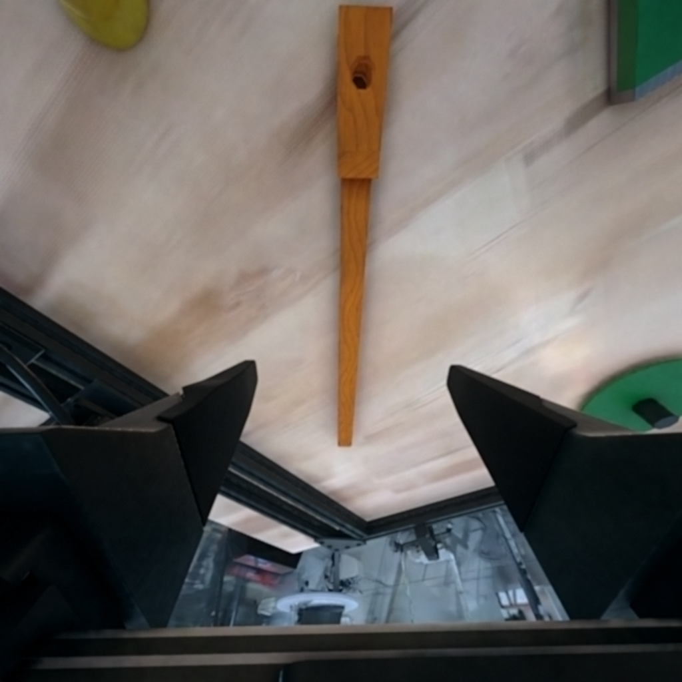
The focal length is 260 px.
Question: distance camera the long orange stick at (355,52)
(A) 9.0 cm
(B) 63.7 cm
(C) 17.3 cm
(D) 33.2 cm
Answer: A

Question: Find the distance between pixel (328,335) and the camera.
(A) 11.1 cm
(B) 6.4 cm
(C) 19.4 cm
Answer: C

Question: Out of pixel (671,469) and pixel (567,226), which one is the farther away?
(A) pixel (567,226)
(B) pixel (671,469)
Answer: A

